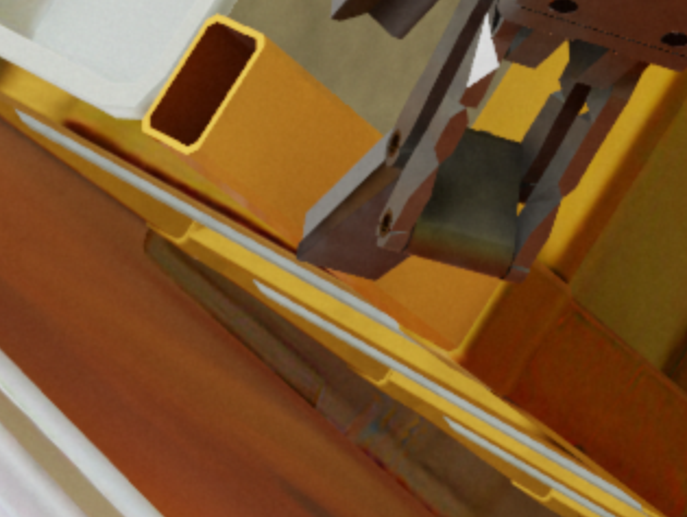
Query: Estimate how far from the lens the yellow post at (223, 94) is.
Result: approx. 58.9 cm
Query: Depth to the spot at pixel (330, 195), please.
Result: approx. 55.3 cm
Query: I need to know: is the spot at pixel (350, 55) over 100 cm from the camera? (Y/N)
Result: N
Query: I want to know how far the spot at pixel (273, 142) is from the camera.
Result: approx. 57.8 cm
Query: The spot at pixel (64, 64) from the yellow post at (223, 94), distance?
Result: approx. 4.6 cm
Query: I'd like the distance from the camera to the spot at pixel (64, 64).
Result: approx. 60.8 cm
